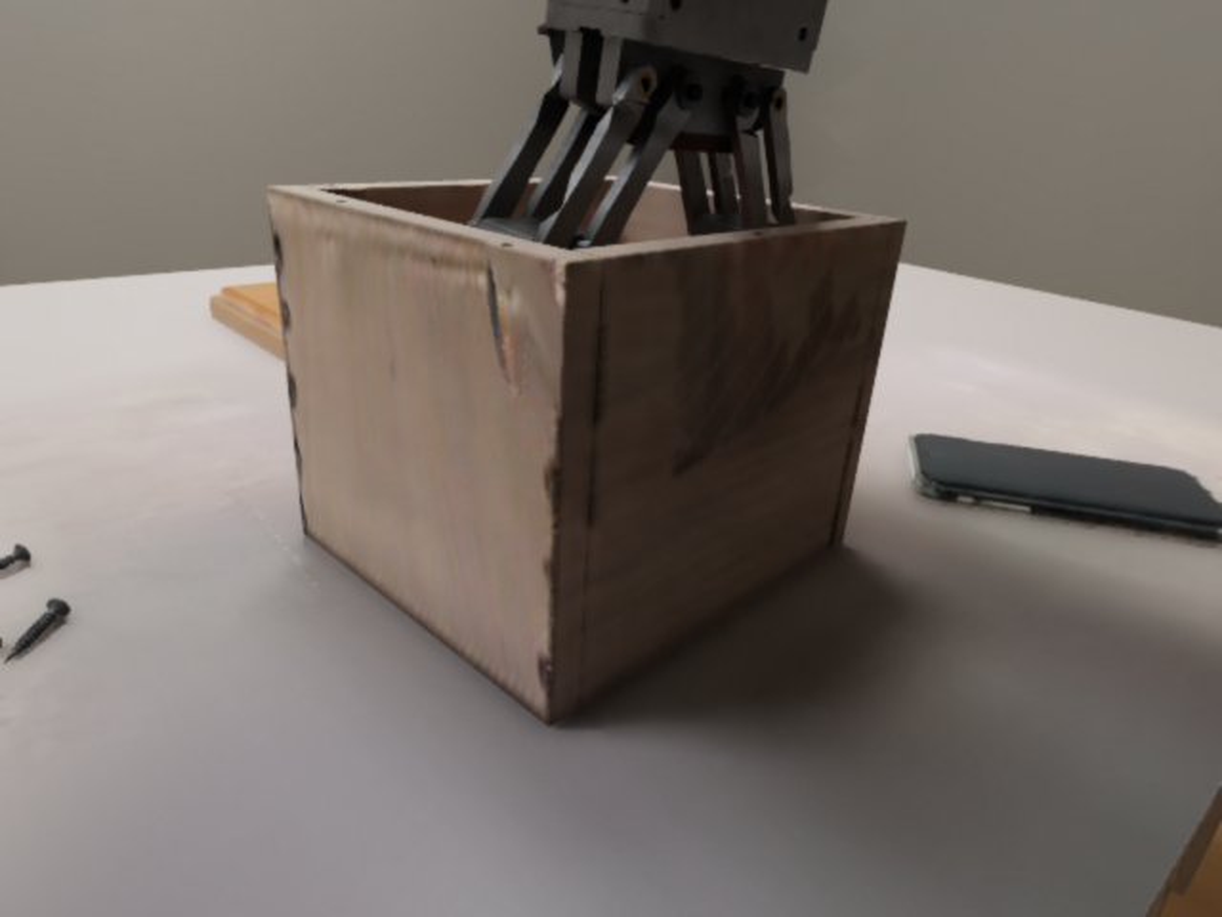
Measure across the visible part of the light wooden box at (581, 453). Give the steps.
Actual span ≈ 21.5 cm
Edge pixels: (294, 450), (858, 456)
Apparent span = √((858 − 294)² + (456 − 450)²) = 564 px
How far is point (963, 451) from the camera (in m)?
0.419
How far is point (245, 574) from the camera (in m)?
0.298
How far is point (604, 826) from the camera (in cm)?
20.5
